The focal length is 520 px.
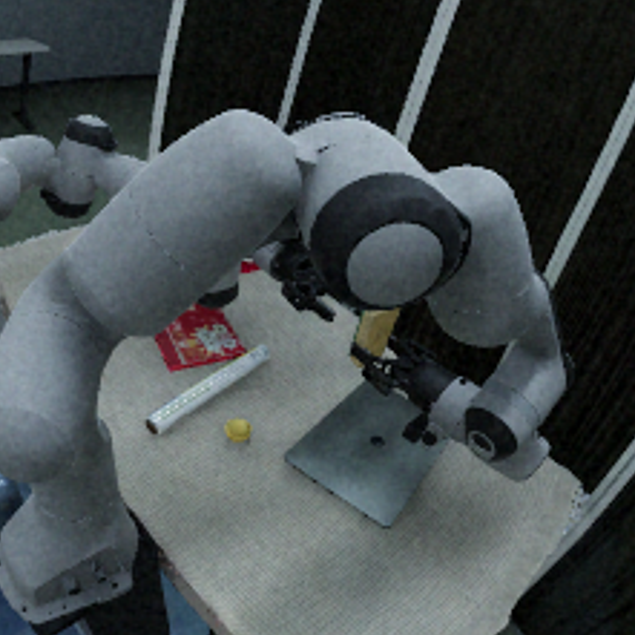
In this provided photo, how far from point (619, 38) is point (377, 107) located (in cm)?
66.8

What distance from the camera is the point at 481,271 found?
42.1cm

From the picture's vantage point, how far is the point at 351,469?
84.5 cm

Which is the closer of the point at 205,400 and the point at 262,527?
the point at 262,527

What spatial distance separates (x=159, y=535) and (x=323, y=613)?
260 mm

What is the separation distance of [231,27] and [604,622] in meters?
1.972

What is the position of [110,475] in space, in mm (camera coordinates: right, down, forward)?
(-240, 172, 541)

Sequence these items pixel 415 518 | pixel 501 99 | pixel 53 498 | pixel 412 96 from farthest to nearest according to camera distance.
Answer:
pixel 412 96
pixel 501 99
pixel 415 518
pixel 53 498

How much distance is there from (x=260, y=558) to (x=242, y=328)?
0.544 meters

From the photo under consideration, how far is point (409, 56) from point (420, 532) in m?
1.143

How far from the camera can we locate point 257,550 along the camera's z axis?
0.703 meters

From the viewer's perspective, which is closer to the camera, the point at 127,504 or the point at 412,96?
the point at 127,504

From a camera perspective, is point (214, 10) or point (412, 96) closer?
point (412, 96)

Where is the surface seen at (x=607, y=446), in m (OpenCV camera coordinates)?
(0.644, 0.286, 1.001)

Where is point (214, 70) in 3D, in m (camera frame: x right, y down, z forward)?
(-0.344, -0.766, 1.482)

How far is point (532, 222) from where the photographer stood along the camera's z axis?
1222 mm

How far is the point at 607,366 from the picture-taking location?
39.85 inches

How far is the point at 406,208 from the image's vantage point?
0.319 meters

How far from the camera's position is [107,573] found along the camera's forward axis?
589 millimetres

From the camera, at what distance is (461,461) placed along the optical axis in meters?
0.930

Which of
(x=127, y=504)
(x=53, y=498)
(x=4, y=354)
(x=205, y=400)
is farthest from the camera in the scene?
(x=205, y=400)

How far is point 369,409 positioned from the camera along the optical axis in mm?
976

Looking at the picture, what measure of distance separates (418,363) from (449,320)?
335 millimetres
